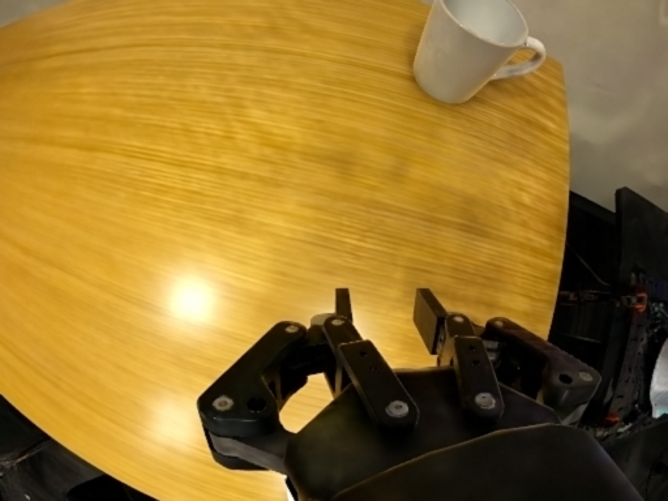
**Measure the straight-line distance from the surface at (35, 380) to the white mug at (459, 38). Answer in a sentence.**
It's about 66.5 centimeters.

**Measure the straight-line distance from the surface at (77, 238) to the surface at (118, 176). Answer in a sentence.**
It's about 9.5 centimeters.

**Measure the straight-line distance from the surface at (609, 208) to the surface at (145, 123). Answer in a sentence.**
It's about 166.5 centimeters.

**Measure the straight-line distance from the surface at (379, 422) to the surface at (278, 343). Answer in a sentence.**
It's about 5.1 centimeters.

**Which lies at a shorter distance from the camera: the white mug at (459, 38) or the surface at (35, 380)? Tell me briefly.**
Going with the white mug at (459, 38).

**Relative to the camera, is the surface at (609, 208) nearer than the surface at (118, 176)?**
no

**How much further from the lens than the surface at (379, 422) is the surface at (278, 343)? Tell me briefly.**
Close to 3.9 centimeters.

**what is distance of the surface at (77, 238) to the camera
Answer in a sentence.**
That's 29.2 centimeters.

